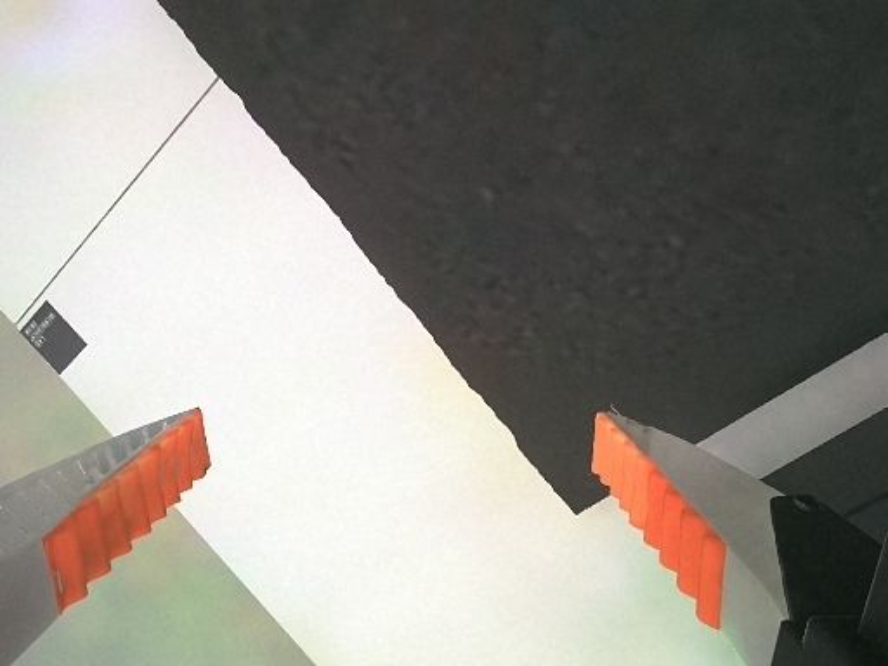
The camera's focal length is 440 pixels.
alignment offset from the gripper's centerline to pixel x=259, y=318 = 4.6 inches left / 0.6 inches down.
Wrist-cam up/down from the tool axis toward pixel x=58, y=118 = Up.
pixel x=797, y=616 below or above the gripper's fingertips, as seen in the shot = Below.
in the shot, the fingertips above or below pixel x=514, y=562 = Above.
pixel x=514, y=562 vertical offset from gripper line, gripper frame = 7.2 inches down.
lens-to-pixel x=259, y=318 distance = 11.8 inches.
